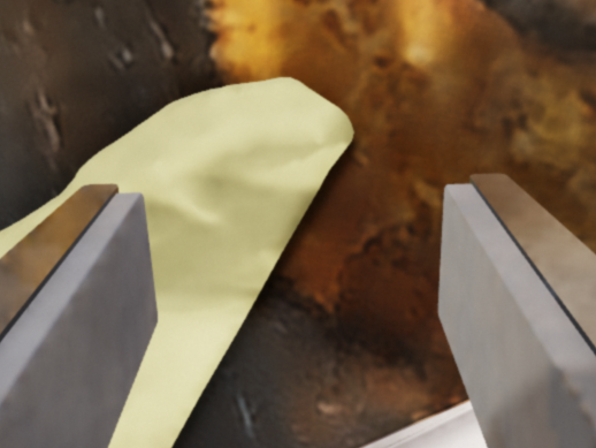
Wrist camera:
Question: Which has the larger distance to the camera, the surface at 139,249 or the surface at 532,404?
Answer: the surface at 139,249

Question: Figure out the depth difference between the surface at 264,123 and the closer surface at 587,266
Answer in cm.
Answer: 11.3 cm

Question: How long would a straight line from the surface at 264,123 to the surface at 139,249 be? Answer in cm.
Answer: 9.5 cm

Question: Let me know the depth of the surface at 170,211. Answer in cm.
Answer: 18.8 cm

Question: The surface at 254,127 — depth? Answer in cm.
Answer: 17.4 cm

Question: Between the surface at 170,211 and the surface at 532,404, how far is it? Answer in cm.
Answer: 14.6 cm

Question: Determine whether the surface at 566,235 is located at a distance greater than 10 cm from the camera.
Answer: no

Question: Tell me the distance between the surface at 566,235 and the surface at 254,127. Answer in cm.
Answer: 11.6 cm

